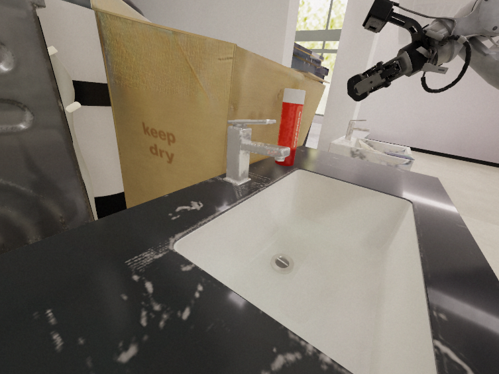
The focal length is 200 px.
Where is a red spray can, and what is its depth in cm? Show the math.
Pixel: (294, 110)
Endpoints: (284, 166), (293, 103)
Apparent size = sqrt((293 - 284)**2 + (166 - 103)**2) = 64 px
Actual size ~ 17.8 cm
Distance from the camera = focal length * actual size / apparent size = 200 * 17.8 / 64 = 55.6 cm
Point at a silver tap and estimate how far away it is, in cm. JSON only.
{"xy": [237, 177], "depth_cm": 44.5}
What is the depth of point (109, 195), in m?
1.135
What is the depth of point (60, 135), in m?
0.416
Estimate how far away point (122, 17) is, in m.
0.489
